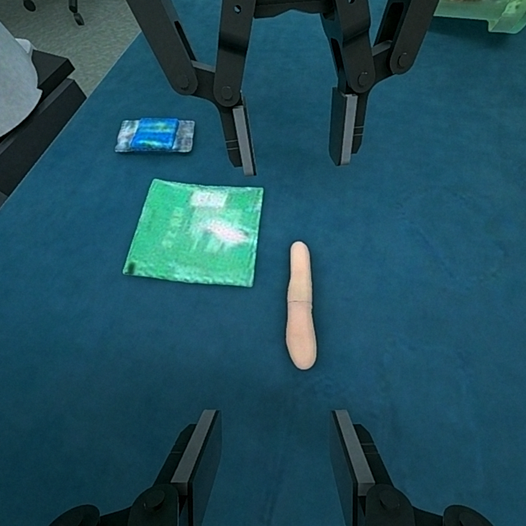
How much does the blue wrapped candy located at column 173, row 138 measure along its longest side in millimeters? 69 mm.
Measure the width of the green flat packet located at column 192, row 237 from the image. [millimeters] 97 mm.
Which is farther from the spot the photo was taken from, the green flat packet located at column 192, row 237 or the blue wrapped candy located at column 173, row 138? The blue wrapped candy.
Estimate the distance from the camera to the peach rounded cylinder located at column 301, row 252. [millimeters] 205 mm.
